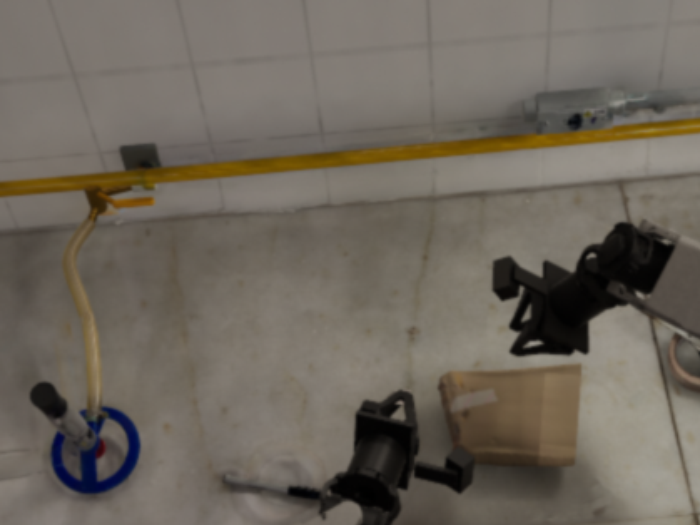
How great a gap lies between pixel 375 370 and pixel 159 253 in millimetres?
374

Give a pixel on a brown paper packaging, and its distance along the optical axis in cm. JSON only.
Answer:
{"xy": [492, 423], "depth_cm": 174.1}

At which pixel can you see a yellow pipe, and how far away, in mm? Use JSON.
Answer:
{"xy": [264, 166], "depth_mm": 1932}

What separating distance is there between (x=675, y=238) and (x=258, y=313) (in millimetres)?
656

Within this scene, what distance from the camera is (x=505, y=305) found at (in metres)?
1.925

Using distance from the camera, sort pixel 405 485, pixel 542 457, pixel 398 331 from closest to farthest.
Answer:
pixel 405 485 < pixel 542 457 < pixel 398 331

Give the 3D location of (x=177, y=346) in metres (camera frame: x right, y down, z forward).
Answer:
(-0.235, 0.115, 1.926)

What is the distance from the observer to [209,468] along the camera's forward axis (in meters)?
1.812

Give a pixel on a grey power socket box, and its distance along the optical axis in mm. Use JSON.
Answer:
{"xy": [598, 117], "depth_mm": 1866}

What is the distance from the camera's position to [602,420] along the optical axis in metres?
1.809

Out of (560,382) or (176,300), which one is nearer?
(560,382)

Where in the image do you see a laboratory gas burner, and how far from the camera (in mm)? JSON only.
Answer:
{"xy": [42, 395], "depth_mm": 1625}

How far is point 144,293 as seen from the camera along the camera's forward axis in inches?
78.08

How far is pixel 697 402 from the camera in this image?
1.814m

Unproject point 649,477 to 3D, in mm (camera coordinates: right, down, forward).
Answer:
(375, 269, 1757)

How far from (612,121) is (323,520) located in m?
0.727

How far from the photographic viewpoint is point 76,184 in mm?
1947

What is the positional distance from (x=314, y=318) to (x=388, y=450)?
1.370 feet

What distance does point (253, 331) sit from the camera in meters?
1.931

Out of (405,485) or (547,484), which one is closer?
(405,485)

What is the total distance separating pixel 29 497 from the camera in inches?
71.21

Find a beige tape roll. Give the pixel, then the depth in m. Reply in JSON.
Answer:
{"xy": [682, 378], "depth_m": 1.816}
